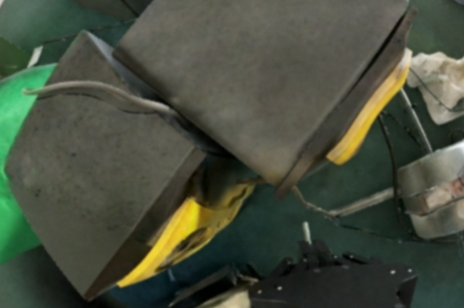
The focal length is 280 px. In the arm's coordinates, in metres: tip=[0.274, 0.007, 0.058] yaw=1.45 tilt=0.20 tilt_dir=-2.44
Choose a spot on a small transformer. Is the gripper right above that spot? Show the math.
Small transformer: pixel (207, 307)
Spot straight below the gripper: (302, 226)
Error right in the image ≈ -0.090 m
Error up in the image ≈ -0.072 m
Image right, in the arm's axes = (cos(yaw), sin(yaw)) = (cos(1.45), sin(1.45)) = (0.121, 0.993)
Image up, in the arm's axes = (-sin(yaw), cos(yaw)) = (-0.993, 0.121)
Move = error right * image right + error up * image up = -0.090 * (0.121, 0.993) + (-0.072) * (-0.993, 0.121) = (0.061, -0.098) m
New position = tip + move = (0.274, 0.007) + (0.061, -0.098) = (0.335, -0.091) m
Length of the move = sqrt(0.061^2 + (-0.098)^2) = 0.115 m
Lined up (within 0.02 m)? 0.115 >= 0.02, so no
